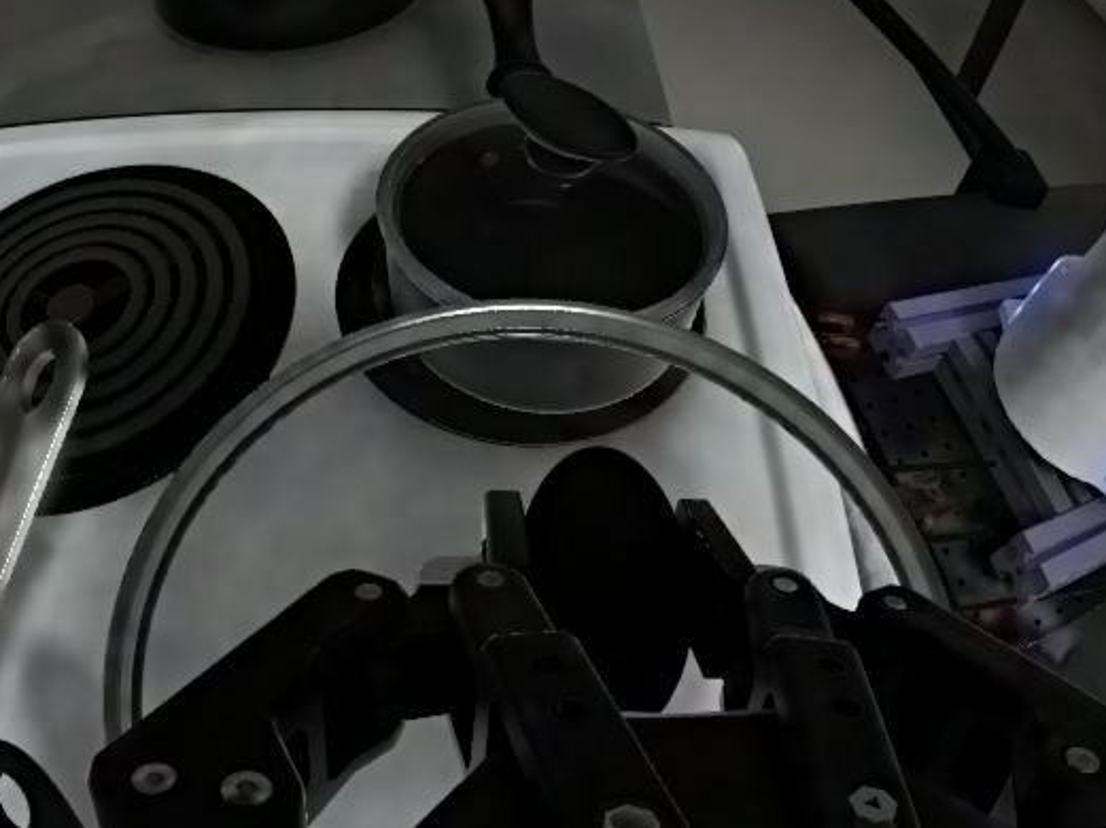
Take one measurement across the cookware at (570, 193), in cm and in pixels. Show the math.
Physical size ~ 15.0 cm
Endpoints: (377, 181), (723, 203)
Size in pixels = sqrt((723 - 377)**2 + (203 - 181)**2) = 347 px
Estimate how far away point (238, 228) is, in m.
0.433
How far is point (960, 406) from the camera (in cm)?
57.0
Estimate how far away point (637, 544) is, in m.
0.158
